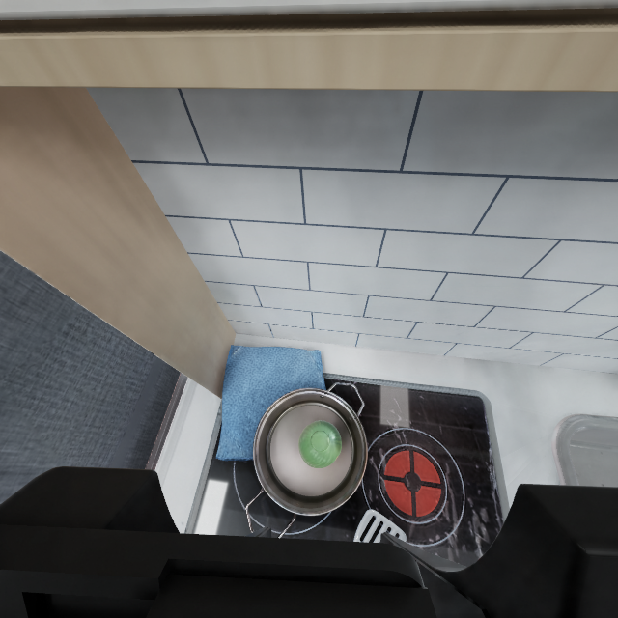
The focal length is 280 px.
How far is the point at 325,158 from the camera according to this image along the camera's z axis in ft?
0.45

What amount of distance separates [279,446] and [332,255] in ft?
0.63

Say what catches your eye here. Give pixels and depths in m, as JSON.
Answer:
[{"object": "spatula", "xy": [367, 515], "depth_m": 0.236}, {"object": "silver pot", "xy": [282, 467], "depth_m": 0.264}]

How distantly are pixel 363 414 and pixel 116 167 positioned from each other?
0.913 feet

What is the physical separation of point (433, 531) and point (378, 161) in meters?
0.29

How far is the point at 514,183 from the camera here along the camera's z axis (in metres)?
0.14

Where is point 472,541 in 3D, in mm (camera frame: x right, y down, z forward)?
(137, 194, 236)

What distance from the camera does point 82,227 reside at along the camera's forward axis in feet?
0.43

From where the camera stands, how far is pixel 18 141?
102 millimetres

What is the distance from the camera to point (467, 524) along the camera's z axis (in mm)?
242

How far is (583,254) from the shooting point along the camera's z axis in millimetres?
168

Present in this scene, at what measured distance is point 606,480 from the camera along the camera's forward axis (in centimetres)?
30.8

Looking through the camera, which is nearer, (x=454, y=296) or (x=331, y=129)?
(x=331, y=129)

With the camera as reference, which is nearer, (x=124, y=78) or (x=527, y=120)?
(x=124, y=78)

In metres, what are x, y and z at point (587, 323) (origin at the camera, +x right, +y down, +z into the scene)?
(0.226, 0.012, 0.229)

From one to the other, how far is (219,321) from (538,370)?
34.6 cm

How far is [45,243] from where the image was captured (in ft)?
0.38

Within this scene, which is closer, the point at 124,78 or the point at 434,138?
the point at 124,78
